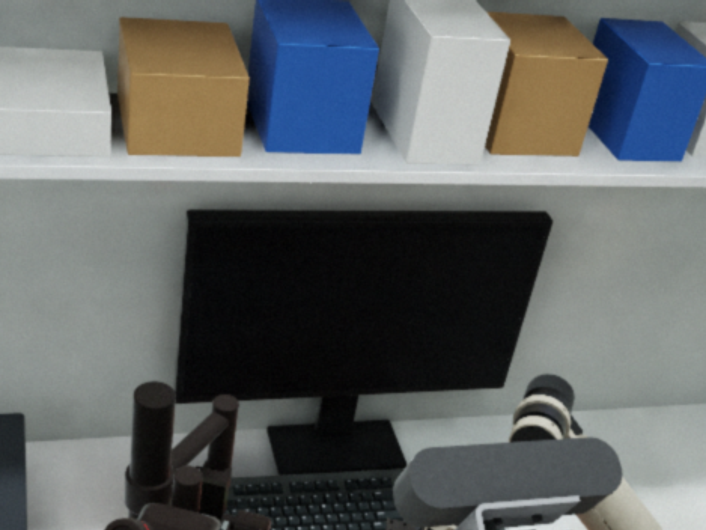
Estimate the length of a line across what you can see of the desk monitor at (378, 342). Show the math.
Real size ≈ 52.8 cm
Edge pixels: (176, 341), (516, 343)
Size in the image = √((516 - 176)² + (343 - 341)²) = 340 px
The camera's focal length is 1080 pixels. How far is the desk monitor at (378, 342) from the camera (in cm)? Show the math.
Distance from the camera = focal length · real size / size in the image = 1080 · 52.8 / 340 = 167.7 cm
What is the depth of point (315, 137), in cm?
129.0
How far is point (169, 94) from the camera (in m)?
1.20
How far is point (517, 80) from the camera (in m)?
1.32
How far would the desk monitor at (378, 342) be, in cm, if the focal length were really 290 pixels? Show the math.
Distance from the camera = focal length · real size / size in the image = 290 · 52.8 / 340 = 45.0 cm
